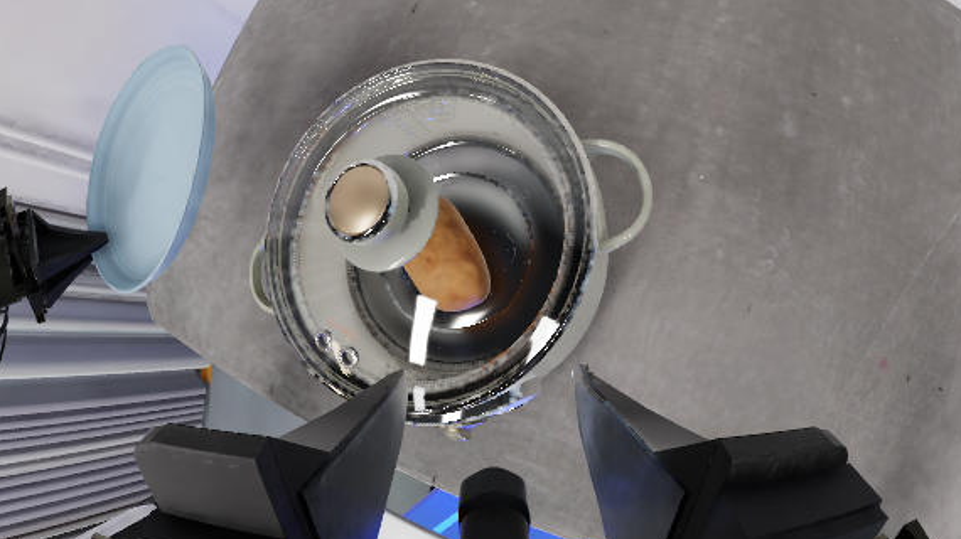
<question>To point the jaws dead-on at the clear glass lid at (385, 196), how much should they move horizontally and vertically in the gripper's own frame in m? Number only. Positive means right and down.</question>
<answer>-0.052, -0.048</answer>
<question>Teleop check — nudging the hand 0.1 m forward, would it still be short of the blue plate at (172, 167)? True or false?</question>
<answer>True</answer>
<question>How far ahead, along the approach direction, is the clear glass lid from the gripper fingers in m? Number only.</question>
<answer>0.100</answer>
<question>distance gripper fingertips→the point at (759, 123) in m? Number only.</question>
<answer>0.374</answer>
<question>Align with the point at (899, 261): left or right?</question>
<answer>right</answer>
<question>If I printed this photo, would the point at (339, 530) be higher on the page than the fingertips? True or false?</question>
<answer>False</answer>
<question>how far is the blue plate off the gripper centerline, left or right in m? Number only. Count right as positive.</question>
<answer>-0.242</answer>
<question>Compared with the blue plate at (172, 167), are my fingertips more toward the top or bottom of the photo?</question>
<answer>Bottom</answer>
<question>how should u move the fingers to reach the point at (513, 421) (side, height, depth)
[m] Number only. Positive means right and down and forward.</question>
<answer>+0.018, +0.162, +0.204</answer>
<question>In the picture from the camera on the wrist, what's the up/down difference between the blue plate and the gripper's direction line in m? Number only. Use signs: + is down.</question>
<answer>-0.079</answer>
